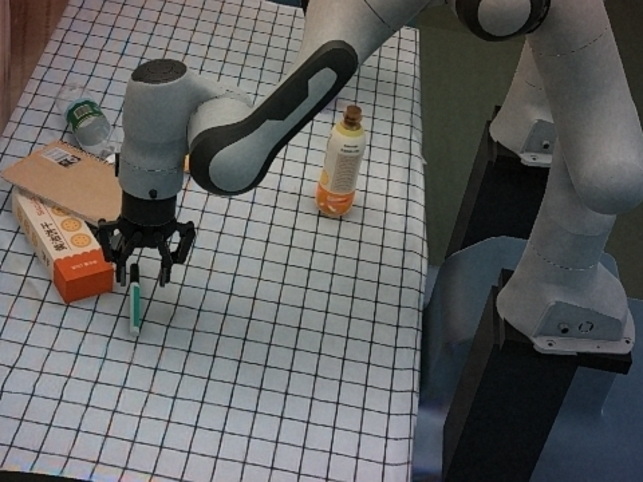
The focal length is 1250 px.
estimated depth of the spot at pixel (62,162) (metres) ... 2.0
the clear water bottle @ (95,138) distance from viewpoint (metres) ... 2.1
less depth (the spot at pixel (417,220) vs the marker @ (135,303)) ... marker @ (135,303)
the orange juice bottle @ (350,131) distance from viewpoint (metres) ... 2.0
